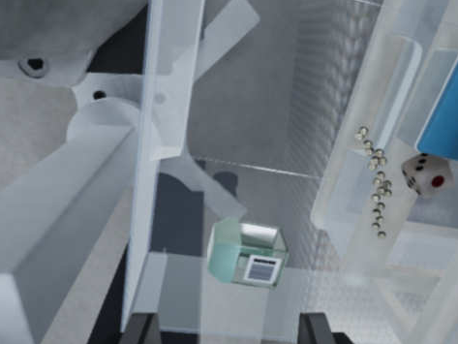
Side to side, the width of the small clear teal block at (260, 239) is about 2.3 cm.
